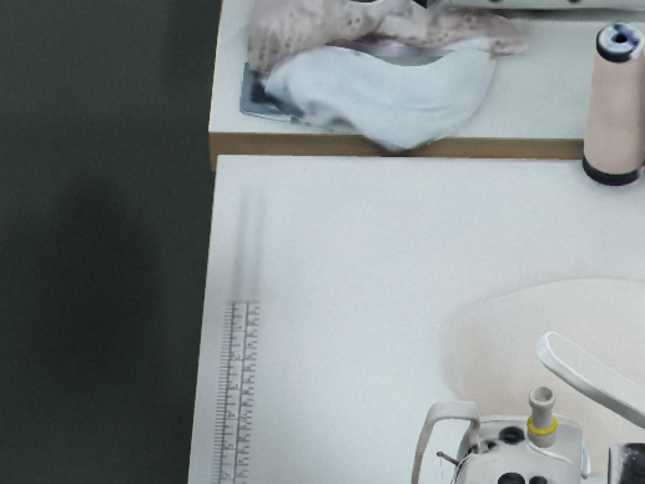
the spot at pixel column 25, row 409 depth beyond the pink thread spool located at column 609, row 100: 0.96 meters
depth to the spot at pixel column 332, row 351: 3.33 meters
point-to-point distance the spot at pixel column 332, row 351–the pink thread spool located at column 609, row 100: 0.25 meters
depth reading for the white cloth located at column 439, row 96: 3.46 meters
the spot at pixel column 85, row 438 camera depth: 4.30 meters
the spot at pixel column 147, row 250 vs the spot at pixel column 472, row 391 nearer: the spot at pixel column 472, row 391
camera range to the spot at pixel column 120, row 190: 4.50 meters
